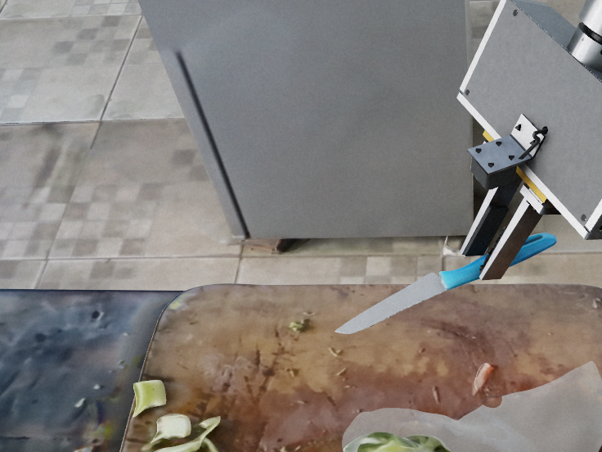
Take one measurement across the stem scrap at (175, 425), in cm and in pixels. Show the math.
Actual size ≈ 2.5 cm
Opposite edges: (157, 428), (190, 424)
Size in the image = √((190 - 157)² + (428 - 424)²) = 33 px
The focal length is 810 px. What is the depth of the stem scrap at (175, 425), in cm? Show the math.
Depth = focal length × actual size / size in the image = 810 × 2.5 / 33 = 61.4 cm
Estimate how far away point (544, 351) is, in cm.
63.7
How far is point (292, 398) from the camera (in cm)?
63.0
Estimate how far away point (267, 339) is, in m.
0.664
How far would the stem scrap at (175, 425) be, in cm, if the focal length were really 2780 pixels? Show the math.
Depth = focal length × actual size / size in the image = 2780 × 2.5 / 33 = 210.6 cm
